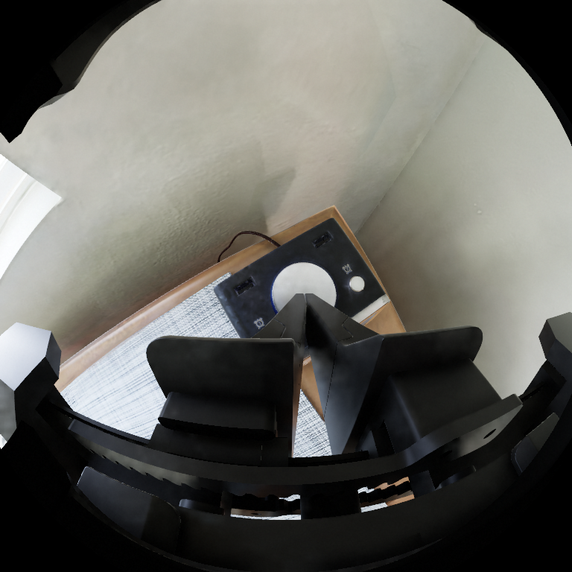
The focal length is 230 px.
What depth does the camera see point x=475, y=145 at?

20.0 cm

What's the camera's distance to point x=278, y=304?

13.4 cm

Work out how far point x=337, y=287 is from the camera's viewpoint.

13.9 cm

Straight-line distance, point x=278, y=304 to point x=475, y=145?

35.9 cm

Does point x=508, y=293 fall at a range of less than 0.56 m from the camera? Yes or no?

yes

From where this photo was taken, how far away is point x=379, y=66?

12.6 cm

